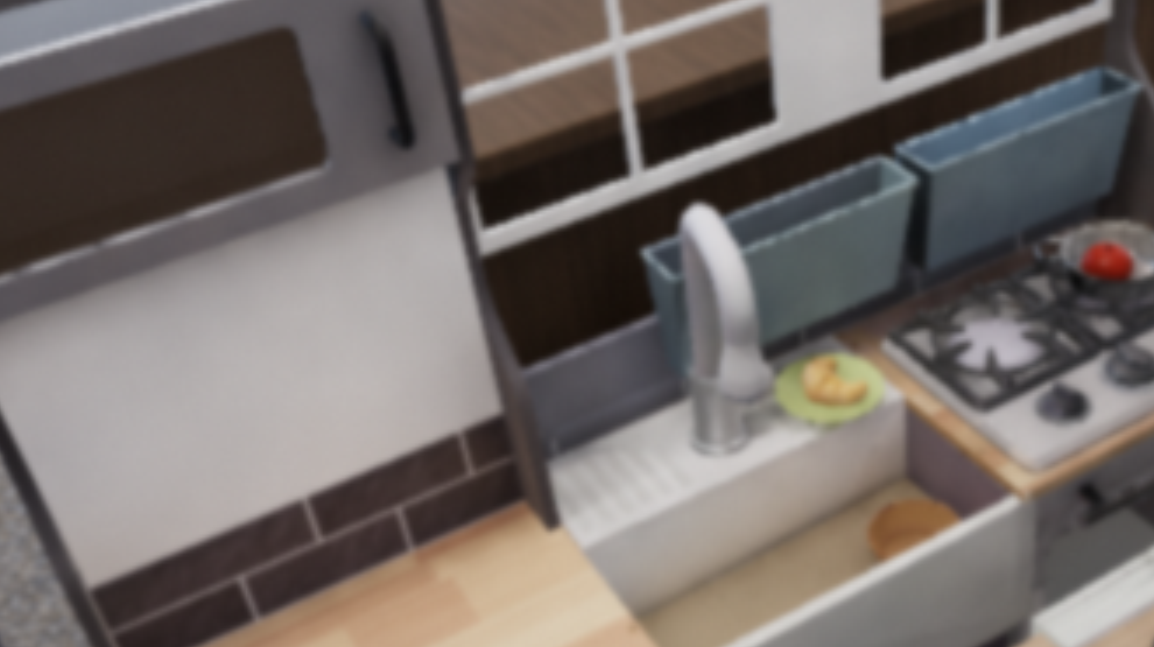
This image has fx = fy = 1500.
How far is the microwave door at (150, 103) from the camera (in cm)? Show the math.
Physical size ~ 15.2 cm
Opposite edges: (127, 21), (194, 255)
Size in pixels = sqrt((194 - 127)**2 + (255 - 21)**2) = 243 px
Distance from the camera = focal length * physical size / size in pixels = 1500 * 15.2 / 243 = 93.8 cm
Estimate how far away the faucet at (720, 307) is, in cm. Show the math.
Physical size ~ 14.4 cm
Opposite edges: (705, 206), (734, 398)
Size in pixels = sqrt((734 - 705)**2 + (398 - 206)**2) = 194 px
Distance from the camera = focal length * physical size / size in pixels = 1500 * 14.4 / 194 = 111.3 cm
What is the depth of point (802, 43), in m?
1.213
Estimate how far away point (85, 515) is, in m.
1.032
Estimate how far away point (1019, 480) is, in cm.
122.0
